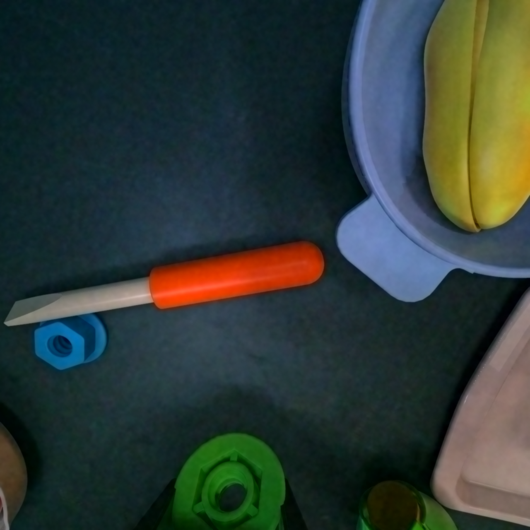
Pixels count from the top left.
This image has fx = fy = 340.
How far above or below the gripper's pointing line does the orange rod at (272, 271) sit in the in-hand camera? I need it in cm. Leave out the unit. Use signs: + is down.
-8
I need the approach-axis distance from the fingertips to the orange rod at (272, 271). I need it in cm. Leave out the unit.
3
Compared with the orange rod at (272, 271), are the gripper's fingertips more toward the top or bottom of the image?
bottom
